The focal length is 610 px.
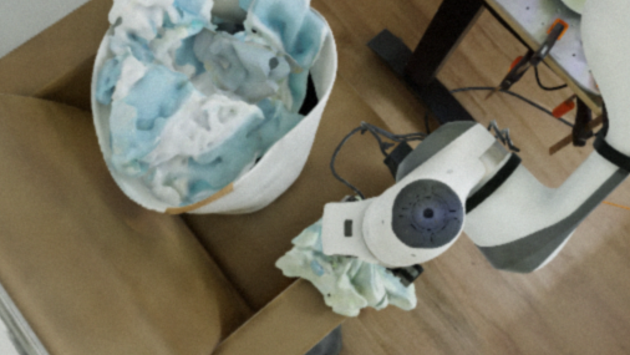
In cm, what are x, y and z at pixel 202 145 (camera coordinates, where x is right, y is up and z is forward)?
(-19.1, 5.5, 102.9)

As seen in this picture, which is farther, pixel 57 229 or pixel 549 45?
pixel 549 45

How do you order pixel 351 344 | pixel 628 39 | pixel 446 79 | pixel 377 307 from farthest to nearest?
pixel 446 79 → pixel 351 344 → pixel 377 307 → pixel 628 39

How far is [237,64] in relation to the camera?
1.04 m

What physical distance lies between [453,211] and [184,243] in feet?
2.27

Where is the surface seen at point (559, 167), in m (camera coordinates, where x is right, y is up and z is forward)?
(0.737, 0.031, 1.891)

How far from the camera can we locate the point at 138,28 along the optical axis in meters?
1.00

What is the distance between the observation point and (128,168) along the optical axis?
3.251 feet

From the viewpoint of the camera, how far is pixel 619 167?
584mm

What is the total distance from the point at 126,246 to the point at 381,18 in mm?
1258

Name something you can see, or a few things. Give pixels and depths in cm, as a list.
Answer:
- white woven hamper [252,194]: 112.6 cm
- blue grey cloth [223,61]: 104.2 cm

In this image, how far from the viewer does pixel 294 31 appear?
1063 mm

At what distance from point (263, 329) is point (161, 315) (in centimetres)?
19.6

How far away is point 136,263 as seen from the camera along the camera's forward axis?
0.95 m

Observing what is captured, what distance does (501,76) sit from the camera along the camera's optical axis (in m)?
1.93

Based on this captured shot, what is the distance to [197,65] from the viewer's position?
3.638 ft

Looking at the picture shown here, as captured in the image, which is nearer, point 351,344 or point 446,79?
point 351,344

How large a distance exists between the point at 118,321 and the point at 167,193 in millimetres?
268
